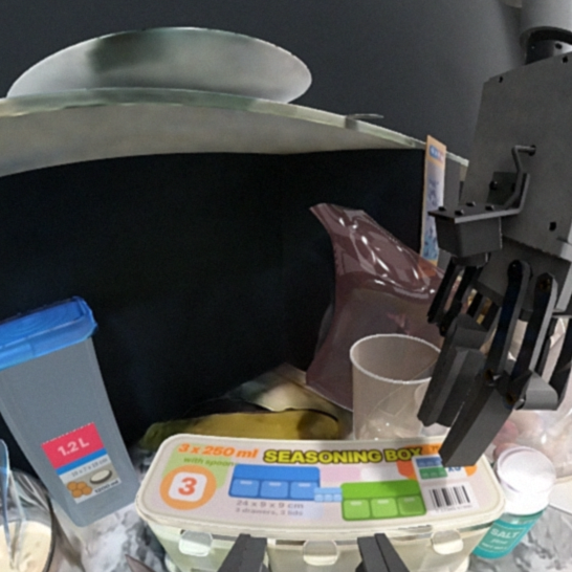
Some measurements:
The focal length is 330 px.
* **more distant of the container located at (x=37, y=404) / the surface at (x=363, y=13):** The surface at (x=363, y=13)
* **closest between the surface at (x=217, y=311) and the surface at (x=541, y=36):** The surface at (x=541, y=36)
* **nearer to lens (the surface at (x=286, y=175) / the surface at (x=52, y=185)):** The surface at (x=52, y=185)
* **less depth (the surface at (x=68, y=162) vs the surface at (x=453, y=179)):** The surface at (x=68, y=162)
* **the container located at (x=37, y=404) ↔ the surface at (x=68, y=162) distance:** 207 mm
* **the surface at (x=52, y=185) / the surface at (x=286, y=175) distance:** 282 mm
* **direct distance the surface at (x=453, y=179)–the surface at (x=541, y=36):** 261 mm
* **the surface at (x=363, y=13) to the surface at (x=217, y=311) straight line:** 589 mm
